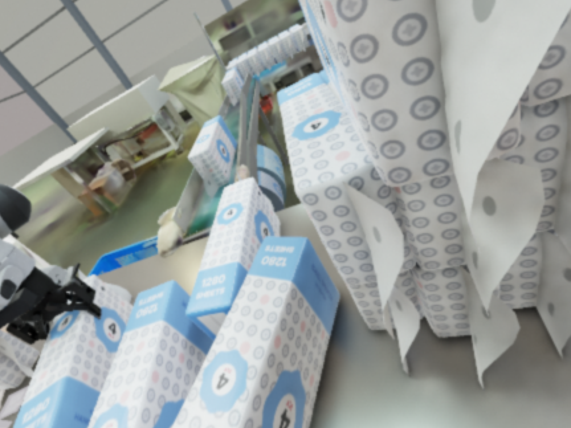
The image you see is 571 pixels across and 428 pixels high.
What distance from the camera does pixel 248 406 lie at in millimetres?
313

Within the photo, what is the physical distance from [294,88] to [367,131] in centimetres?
33.3

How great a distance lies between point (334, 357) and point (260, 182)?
4.267 ft

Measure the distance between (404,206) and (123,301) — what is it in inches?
26.70

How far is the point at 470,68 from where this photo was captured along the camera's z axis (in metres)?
0.120

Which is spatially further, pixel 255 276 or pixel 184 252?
pixel 184 252

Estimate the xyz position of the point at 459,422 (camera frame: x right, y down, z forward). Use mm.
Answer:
(186, 224, 379)

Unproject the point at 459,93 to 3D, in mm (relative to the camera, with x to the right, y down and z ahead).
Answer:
(78, -57, 133)

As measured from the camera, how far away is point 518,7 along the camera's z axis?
0.310ft

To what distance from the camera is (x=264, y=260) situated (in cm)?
43.8

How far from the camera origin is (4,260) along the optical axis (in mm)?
419

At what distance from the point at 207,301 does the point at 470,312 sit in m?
0.331

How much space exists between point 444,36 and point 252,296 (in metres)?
0.354

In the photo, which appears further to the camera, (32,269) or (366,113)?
(32,269)

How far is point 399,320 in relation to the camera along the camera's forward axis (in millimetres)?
387

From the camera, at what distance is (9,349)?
0.639 m

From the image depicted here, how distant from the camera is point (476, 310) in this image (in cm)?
35.4

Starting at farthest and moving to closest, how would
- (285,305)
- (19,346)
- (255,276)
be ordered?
(19,346)
(255,276)
(285,305)

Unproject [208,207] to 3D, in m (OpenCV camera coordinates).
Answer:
(-0.272, -0.031, 0.934)

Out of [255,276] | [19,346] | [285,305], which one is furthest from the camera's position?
[19,346]

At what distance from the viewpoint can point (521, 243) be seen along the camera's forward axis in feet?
0.715

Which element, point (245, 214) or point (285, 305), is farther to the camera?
point (245, 214)

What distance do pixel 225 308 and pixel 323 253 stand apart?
263mm
